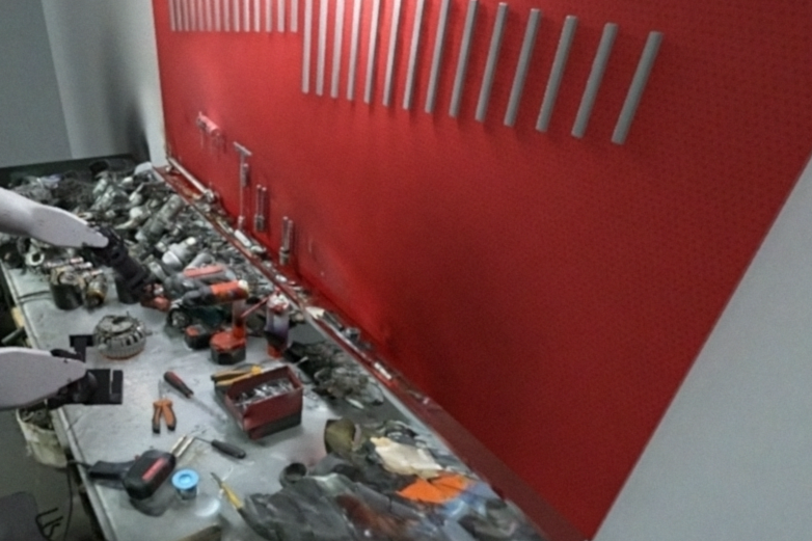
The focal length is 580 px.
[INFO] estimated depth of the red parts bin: 130 centimeters
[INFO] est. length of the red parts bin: 17 centimeters
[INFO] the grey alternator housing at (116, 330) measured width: 13 centimeters
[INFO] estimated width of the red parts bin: 12 centimeters
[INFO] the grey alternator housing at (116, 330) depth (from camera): 147 centimeters
